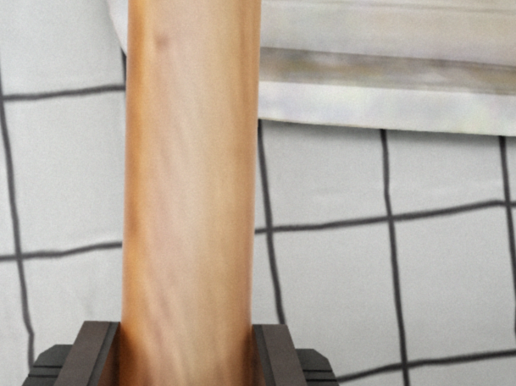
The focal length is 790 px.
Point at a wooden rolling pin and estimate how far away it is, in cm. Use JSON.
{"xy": [192, 361], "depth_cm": 14.2}
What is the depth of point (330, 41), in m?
0.241
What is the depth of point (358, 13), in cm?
24.1
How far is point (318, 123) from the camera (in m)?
0.227
